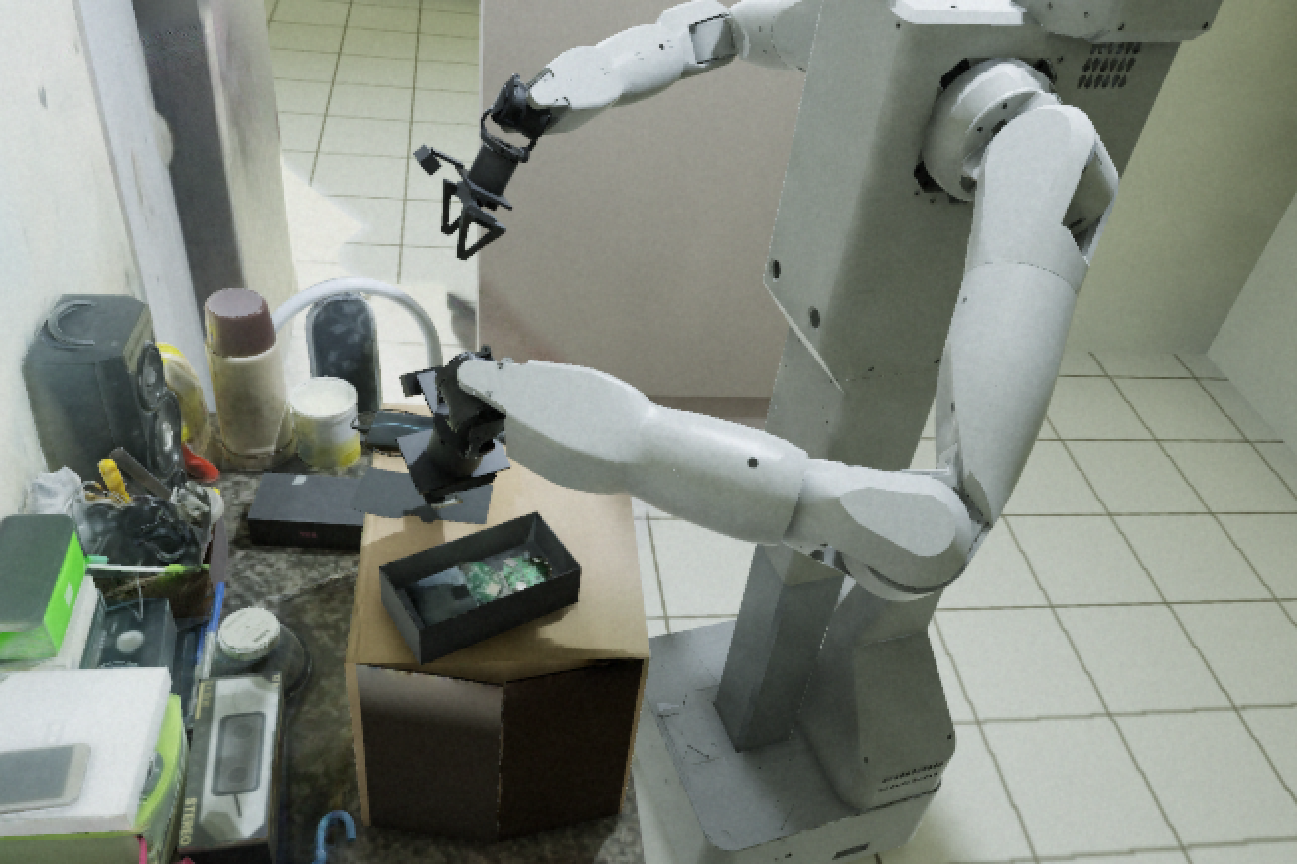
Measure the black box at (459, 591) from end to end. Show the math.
Actual span ≈ 19.5 cm
Edge pixels: (392, 619), (566, 548)
Span in pixels = √((566 − 392)² + (619 − 548)²) = 188 px
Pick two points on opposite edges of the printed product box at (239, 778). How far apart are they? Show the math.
Actual span ≈ 10.7 cm
Edge pixels: (187, 775), (281, 782)
Span in pixels = √((281 − 187)² + (782 − 775)²) = 94 px
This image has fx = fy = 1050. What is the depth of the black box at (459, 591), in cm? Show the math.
Distance = focal length × actual span / span in pixels = 1050 × 19.5 / 188 = 108.9 cm
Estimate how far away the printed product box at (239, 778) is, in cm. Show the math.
Distance = focal length × actual span / span in pixels = 1050 × 10.7 / 94 = 119.5 cm
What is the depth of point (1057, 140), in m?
1.054
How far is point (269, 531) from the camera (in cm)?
152.4
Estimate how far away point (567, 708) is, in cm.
111.1
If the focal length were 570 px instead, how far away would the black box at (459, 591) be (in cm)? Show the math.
Distance = focal length × actual span / span in pixels = 570 × 19.5 / 188 = 59.1 cm
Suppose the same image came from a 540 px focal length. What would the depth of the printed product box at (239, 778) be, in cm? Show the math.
Distance = focal length × actual span / span in pixels = 540 × 10.7 / 94 = 61.5 cm
